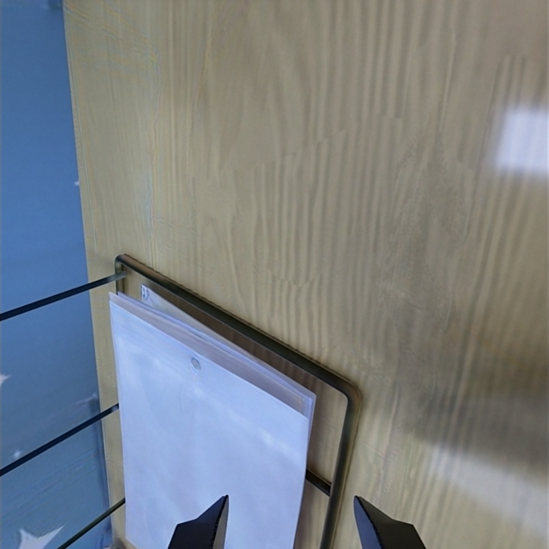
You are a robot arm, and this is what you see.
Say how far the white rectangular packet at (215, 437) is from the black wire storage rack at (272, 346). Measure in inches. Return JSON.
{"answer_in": 3}
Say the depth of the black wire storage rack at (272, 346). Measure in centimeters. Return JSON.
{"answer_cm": 26}
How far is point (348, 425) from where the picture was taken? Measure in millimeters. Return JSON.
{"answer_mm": 235}
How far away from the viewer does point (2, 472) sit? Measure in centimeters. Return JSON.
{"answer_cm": 33}
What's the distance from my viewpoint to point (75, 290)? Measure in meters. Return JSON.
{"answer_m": 0.32}
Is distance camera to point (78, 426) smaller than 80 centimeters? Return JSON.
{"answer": true}
